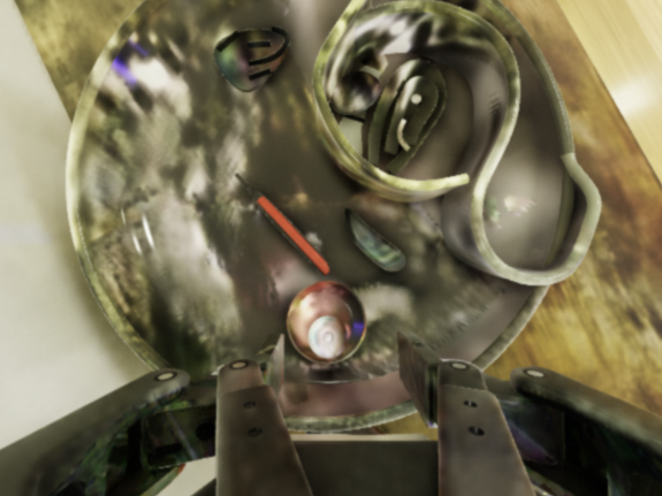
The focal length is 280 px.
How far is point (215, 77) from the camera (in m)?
0.187
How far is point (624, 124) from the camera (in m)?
0.190
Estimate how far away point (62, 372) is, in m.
0.129
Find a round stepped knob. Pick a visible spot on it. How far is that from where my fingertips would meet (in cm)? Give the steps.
Where the fingertips would meet: pixel (342, 351), depth ≈ 13.2 cm
Round stepped knob: pixel (320, 311), depth ≈ 16.0 cm
Ahead = object depth − fingertip depth = 16.0 − 13.2 = 2.8 cm
Right of the fingertips ≈ -1.1 cm
Down from the fingertips ≈ -1.1 cm
Straight-line distance = √(ahead² + right² + down²) = √(2.8² + (-1.1)² + (-1.1)²) = 3.2 cm
